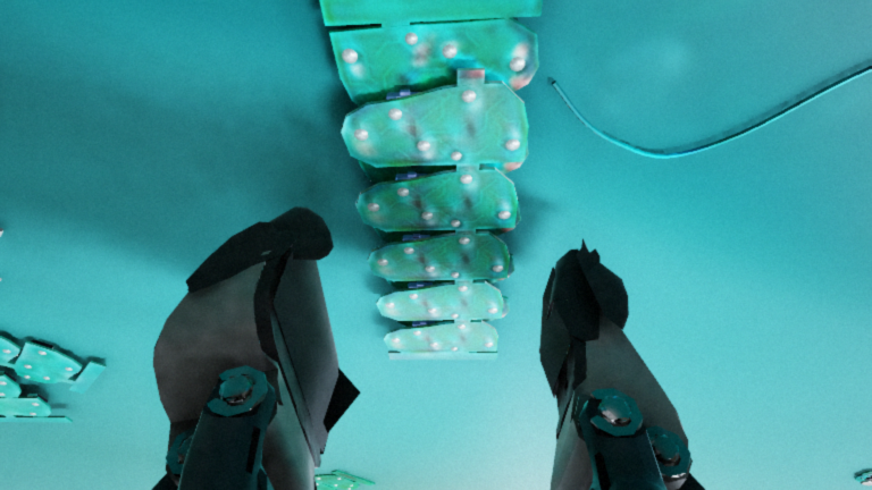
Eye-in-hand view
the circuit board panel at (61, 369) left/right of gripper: left
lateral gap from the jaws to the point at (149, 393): left: 131 mm
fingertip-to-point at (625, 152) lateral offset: right: 43 mm
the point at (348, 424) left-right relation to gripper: left
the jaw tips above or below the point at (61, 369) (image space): above
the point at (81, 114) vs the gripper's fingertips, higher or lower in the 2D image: higher
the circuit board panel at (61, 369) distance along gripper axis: 17 mm
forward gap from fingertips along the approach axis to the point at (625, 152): 6 mm
